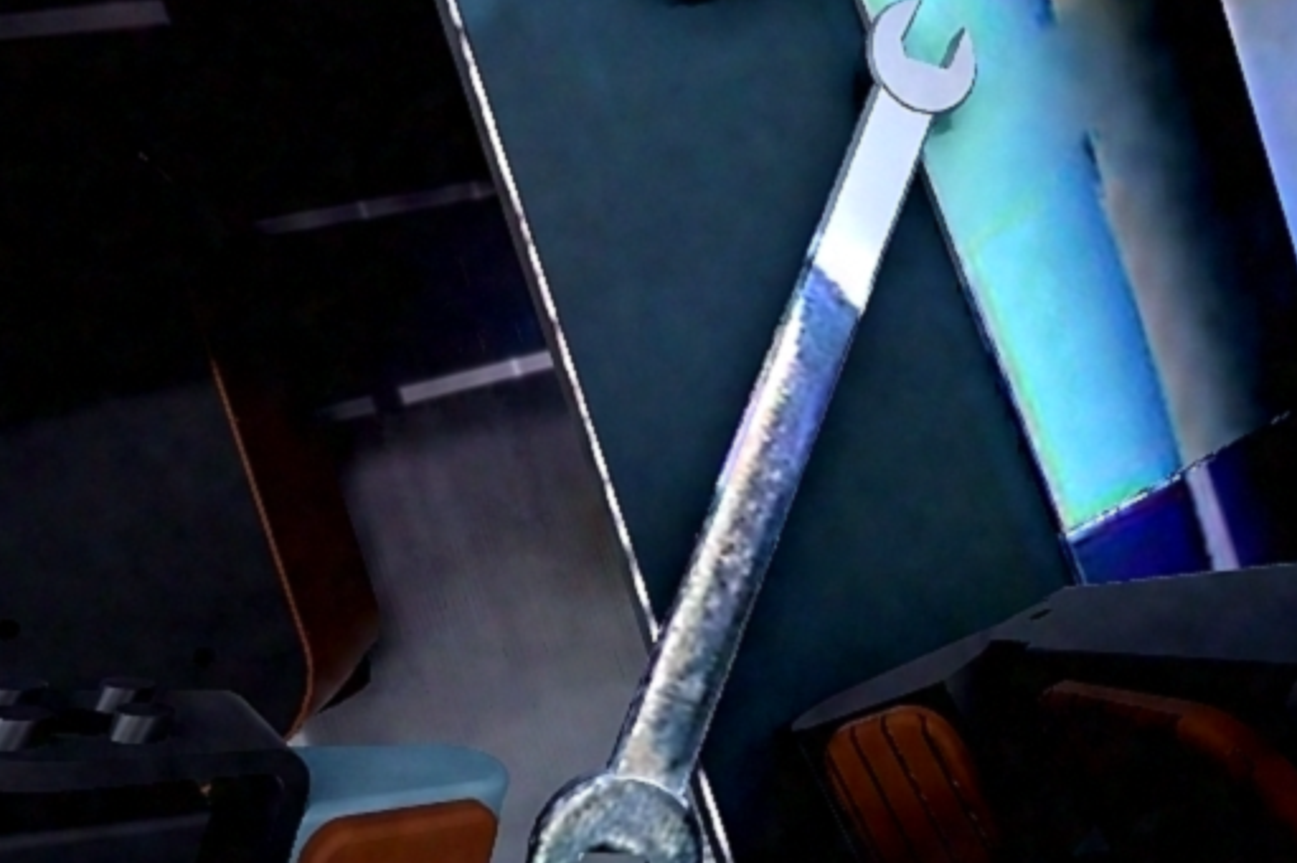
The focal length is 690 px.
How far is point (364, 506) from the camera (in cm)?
72.8
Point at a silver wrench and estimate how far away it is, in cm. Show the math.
Pixel: (714, 605)
Edges: (616, 852), (931, 66)
Size in pixels = √((931 − 616)² + (852 − 66)²) = 847 px
Real size ≈ 10.9 cm
Depth = focal length × real size / size in pixels = 690 × 10.9 / 847 = 8.9 cm
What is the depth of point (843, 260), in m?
0.091
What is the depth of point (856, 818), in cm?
7.2
